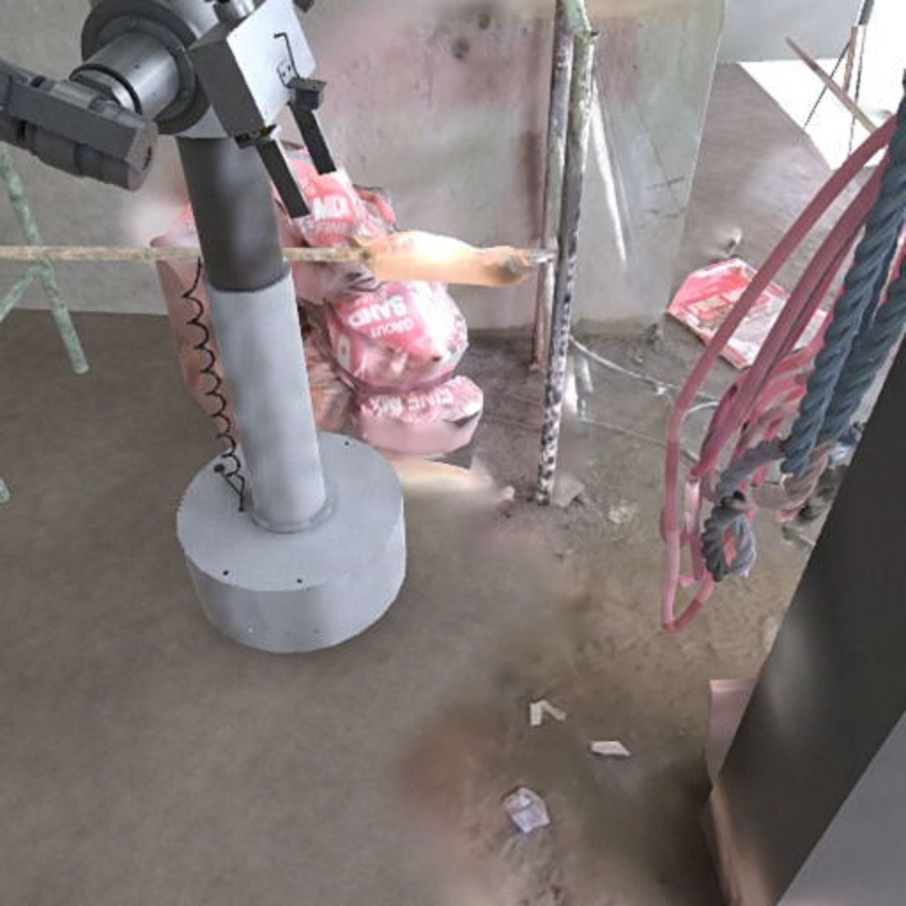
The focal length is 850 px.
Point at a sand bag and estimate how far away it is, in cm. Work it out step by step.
Location: (383, 337)
Edge pixels: (332, 347), (463, 318)
Apparent size = √((463 − 332)² + (347 − 318)²) = 134 px
True size ≈ 37.7 cm
Distance = focal length × true size ÷ apparent size = 850 × 37.7 ÷ 134 = 239.1 cm
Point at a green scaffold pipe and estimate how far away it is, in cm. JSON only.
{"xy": [577, 131], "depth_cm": 161.3}
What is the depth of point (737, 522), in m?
1.298
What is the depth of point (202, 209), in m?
1.389
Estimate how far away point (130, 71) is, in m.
1.010
